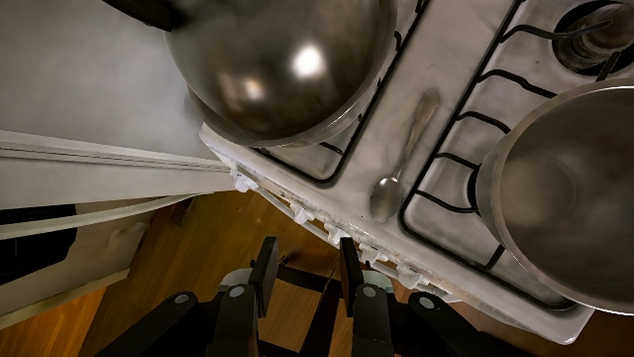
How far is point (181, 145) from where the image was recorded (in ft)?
1.544

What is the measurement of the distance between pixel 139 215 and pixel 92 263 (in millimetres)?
337

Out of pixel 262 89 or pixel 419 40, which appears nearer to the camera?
pixel 262 89

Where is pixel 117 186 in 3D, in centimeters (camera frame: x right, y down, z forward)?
(-35.4, 1.5, 38.4)

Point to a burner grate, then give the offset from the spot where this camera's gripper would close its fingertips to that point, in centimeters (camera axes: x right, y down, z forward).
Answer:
(361, 118), offset (6.8, -12.7, 17.9)

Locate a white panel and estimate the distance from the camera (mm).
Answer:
(61,183), 309 mm

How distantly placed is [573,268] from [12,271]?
170.7 centimetres

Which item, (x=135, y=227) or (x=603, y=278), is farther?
(x=135, y=227)

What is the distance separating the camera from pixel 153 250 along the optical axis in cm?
152.1

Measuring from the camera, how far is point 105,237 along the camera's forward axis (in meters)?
1.282

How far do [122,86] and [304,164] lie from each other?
0.955ft

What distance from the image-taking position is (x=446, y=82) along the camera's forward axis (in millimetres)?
299

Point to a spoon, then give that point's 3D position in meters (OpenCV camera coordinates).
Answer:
(379,201), at (0.089, 0.033, 0.305)

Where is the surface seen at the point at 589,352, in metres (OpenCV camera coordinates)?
(1.263, 0.804, 1.002)

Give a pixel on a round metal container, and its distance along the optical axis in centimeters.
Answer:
[217, 126], 21.1 centimeters

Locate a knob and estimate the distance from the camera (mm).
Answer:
[305, 216], 385 mm

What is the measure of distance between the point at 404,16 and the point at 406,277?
1.345 feet

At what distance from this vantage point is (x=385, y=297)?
8.1 centimetres

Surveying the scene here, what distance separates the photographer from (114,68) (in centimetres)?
30.0

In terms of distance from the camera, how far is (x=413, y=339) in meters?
0.076

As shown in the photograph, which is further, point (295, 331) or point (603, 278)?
point (295, 331)

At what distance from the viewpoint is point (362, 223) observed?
31.8 cm
